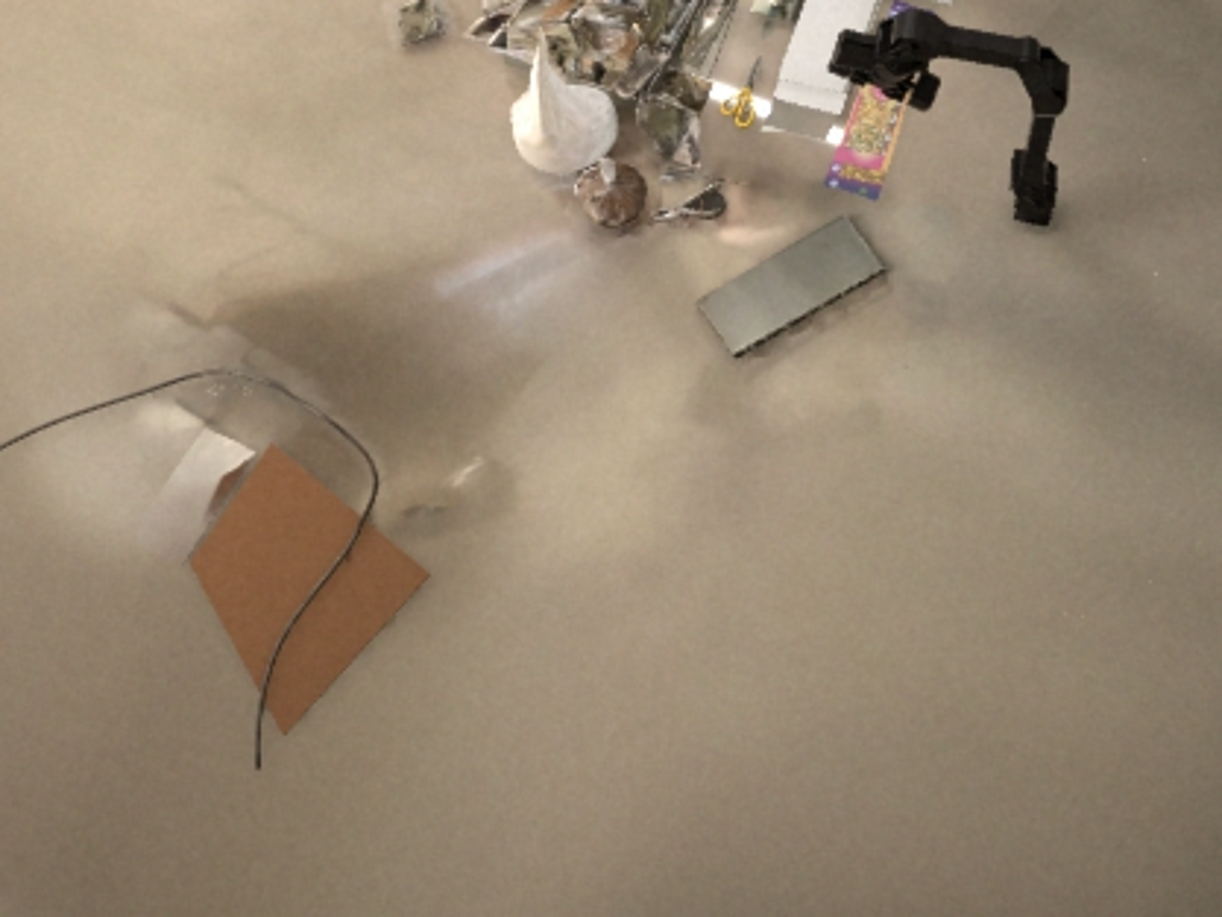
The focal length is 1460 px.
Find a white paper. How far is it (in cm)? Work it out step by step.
Position in the image: (194, 511)
Endpoints: (154, 553), (228, 439)
Size in the image = √((228 - 154)² + (553 - 439)²) = 136 px
Actual size ≈ 24.0 cm
Distance from the camera = focal length · actual size / size in the image = 1460 · 24.0 / 136 = 257.6 cm
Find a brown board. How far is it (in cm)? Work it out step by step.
Position in the image: (273, 569)
Endpoints: (224, 626), (314, 477)
Size in the image = √((314 - 224)² + (626 - 477)²) = 174 px
Actual size ≈ 29.9 cm
Distance from the camera = focal length · actual size / size in the image = 1460 · 29.9 / 174 = 250.9 cm
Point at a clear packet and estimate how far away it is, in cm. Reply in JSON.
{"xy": [707, 19], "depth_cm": 292.1}
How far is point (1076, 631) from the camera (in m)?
2.360
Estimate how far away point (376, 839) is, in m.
2.335
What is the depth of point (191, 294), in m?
2.813
